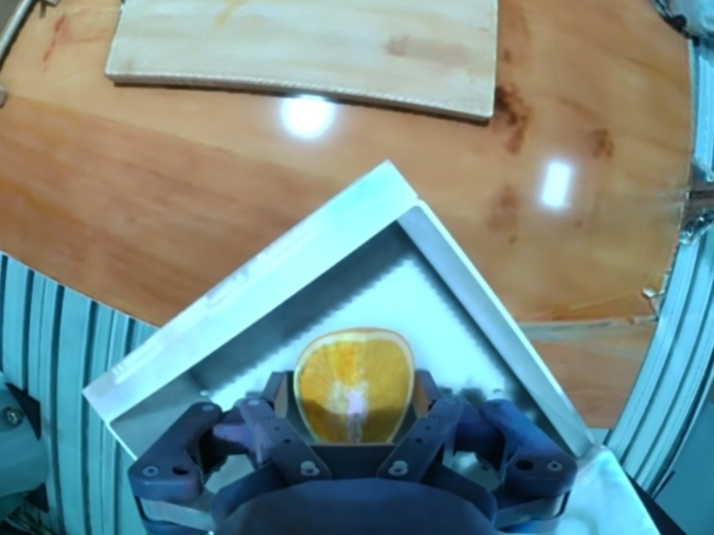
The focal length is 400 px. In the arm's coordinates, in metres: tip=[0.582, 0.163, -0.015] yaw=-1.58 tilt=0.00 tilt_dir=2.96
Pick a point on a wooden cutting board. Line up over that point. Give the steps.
Wooden cutting board: at (262, 16)
Where the gripper would land: (350, 377)
Error right in the picture ≈ -0.070 m
Error up in the picture ≈ 0.248 m
Picture right, in the arm's axes = (cos(yaw), sin(yaw)) = (cos(-1.58), sin(-1.58)) = (-0.009, -1.000)
Picture up, in the arm's axes = (-sin(yaw), cos(yaw)) = (1.000, -0.009)
Move = error right · picture right + error up · picture up = -0.070 · (-0.009, -1.000) + 0.248 · (1.000, -0.009) = (0.249, 0.068) m
Goal = tip + move = (0.582, 0.163) + (0.249, 0.068) = (0.831, 0.231) m
Length of the move = √(0.249² + 0.068²) = 0.258 m
Lined up already (within 0.02 m)? 0.258 ≥ 0.02, so no
